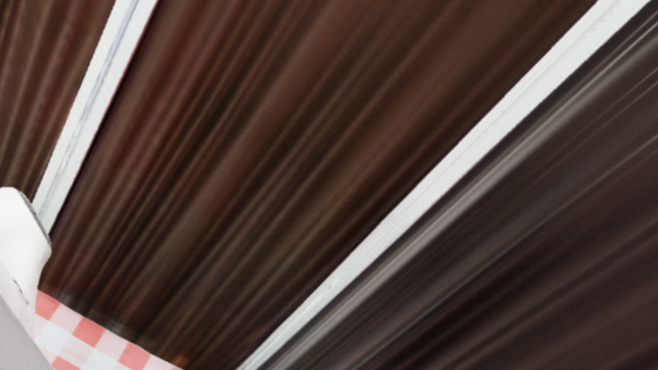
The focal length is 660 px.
point 13,234 range from camera ... 55.9 centimeters
point 76,347 range from camera ... 97.2 centimeters
point 29,217 range from camera ... 56.8 centimeters
point 1,342 range from camera ... 40.7 centimeters
point 16,218 range from camera ... 56.2 centimeters
point 19,355 range from camera ... 40.6 centimeters
